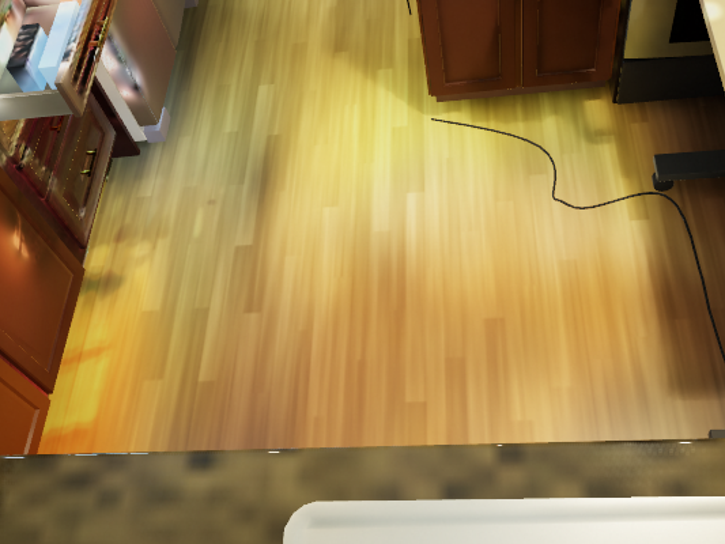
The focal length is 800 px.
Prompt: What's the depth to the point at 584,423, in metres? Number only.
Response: 2.12

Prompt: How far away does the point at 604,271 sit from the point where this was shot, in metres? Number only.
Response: 2.37

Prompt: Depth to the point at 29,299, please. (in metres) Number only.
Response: 2.21

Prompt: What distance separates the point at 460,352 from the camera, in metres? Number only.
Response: 2.30

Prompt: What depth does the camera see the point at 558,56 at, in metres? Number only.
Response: 2.54

